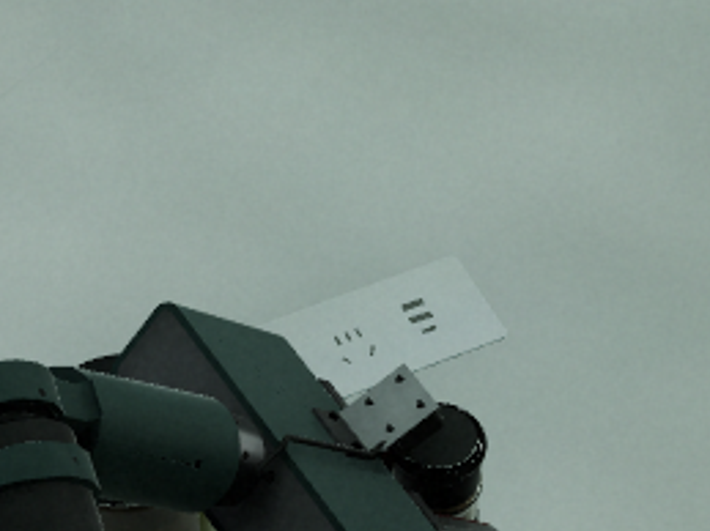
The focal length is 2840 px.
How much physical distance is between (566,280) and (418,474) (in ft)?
1.379

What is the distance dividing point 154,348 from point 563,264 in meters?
0.485

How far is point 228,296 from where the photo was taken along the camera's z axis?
5.269 feet

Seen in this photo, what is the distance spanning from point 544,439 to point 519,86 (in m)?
0.267

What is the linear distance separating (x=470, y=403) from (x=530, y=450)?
4.5cm

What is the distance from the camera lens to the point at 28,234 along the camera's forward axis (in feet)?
5.386

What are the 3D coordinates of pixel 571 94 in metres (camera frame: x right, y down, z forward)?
(0.129, -0.102, 1.704)

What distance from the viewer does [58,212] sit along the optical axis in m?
1.652

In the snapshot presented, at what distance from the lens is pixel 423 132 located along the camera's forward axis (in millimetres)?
1687

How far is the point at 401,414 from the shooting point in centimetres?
117.7

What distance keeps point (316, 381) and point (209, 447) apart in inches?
4.81

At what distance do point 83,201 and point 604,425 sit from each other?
33.8 centimetres

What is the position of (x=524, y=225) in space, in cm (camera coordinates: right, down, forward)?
(9.7, -2.3, 163.6)

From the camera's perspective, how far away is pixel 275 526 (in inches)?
44.10

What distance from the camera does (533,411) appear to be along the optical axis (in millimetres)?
1547

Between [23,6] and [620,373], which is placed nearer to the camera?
[620,373]

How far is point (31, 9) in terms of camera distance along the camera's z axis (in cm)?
176.7

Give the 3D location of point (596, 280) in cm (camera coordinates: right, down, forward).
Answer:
(13.5, 0.8, 160.7)

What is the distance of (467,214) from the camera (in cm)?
164.3
